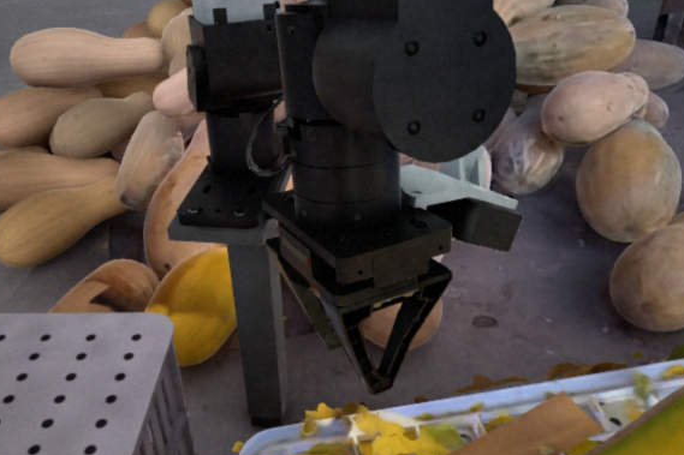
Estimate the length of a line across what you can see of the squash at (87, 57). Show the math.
True size: about 11.0 cm
Endpoints: (87, 31), (87, 84)
Size in the image = 84 - 31 = 53 px
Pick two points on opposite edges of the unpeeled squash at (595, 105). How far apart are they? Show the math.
True size: about 12.5 cm
Endpoints: (573, 74), (612, 129)
Size in the image = sqrt((612 - 573)^2 + (129 - 74)^2) = 67 px
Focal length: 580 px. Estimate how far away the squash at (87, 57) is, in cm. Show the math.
Depth = focal length * true size / size in the image = 580 * 11.0 / 53 = 120.4 cm
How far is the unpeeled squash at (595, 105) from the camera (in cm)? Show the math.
Depth = focal length * true size / size in the image = 580 * 12.5 / 67 = 108.2 cm
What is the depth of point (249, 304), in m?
0.62
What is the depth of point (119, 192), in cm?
96.3
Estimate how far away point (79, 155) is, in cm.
110.1
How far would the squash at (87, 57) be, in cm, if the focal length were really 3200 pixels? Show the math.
Depth = focal length * true size / size in the image = 3200 * 11.0 / 53 = 664.2 cm
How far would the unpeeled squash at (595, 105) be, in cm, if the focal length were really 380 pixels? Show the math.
Depth = focal length * true size / size in the image = 380 * 12.5 / 67 = 70.9 cm
